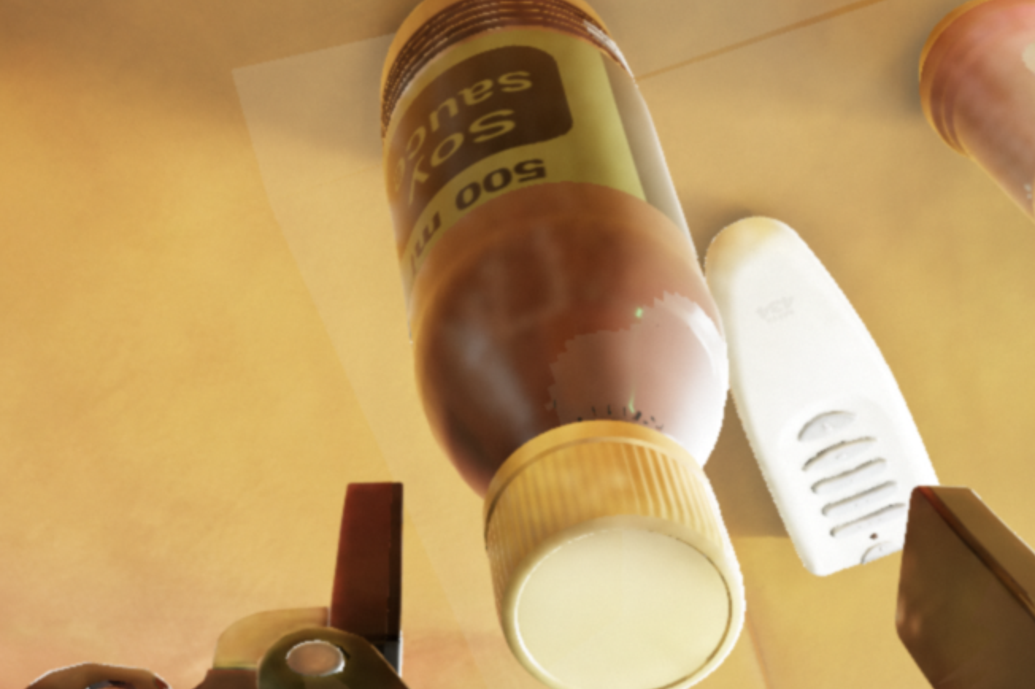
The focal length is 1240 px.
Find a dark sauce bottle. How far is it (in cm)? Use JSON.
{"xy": [583, 305], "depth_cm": 19.3}
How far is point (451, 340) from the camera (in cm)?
20.3
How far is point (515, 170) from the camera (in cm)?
22.7
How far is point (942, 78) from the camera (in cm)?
33.2
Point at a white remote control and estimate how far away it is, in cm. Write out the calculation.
Position in the image: (815, 359)
Endpoints: (741, 419), (884, 358)
Apparent size = √((884 − 741)² + (419 − 358)²) = 155 px
True size ≈ 4.6 cm
Depth = focal length × true size ÷ apparent size = 1240 × 4.6 ÷ 155 = 36.8 cm
